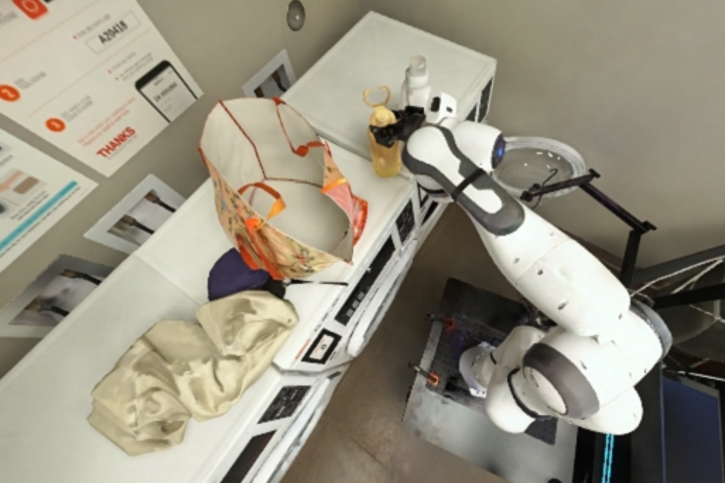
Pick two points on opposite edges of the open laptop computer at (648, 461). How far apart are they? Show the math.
Physical size ≈ 33.9 cm
Edge pixels: (605, 464), (722, 457)
Size in the image = √((722 - 605)² + (464 - 457)²) = 117 px
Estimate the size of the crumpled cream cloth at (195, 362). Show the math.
Physical size ≈ 50.3 cm
Edge pixels: (114, 444), (267, 291)
Size in the image = √((267 - 114)² + (444 - 291)²) = 216 px
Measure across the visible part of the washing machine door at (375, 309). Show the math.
Physical size ≈ 56.6 cm
Edge pixels: (349, 353), (416, 244)
Size in the image = √((416 - 349)² + (353 - 244)²) = 128 px
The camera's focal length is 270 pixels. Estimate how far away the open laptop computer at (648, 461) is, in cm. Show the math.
Depth = focal length · physical size / size in the image = 270 · 33.9 / 117 = 78.2 cm
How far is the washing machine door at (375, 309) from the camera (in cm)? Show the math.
Depth = focal length · physical size / size in the image = 270 · 56.6 / 128 = 119.4 cm
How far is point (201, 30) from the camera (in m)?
0.876
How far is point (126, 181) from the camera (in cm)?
90.1
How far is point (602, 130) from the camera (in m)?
1.271
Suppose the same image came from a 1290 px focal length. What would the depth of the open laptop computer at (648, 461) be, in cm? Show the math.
Depth = focal length · physical size / size in the image = 1290 · 33.9 / 117 = 373.8 cm
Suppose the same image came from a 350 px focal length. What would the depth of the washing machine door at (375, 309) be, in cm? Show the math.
Depth = focal length · physical size / size in the image = 350 · 56.6 / 128 = 154.8 cm
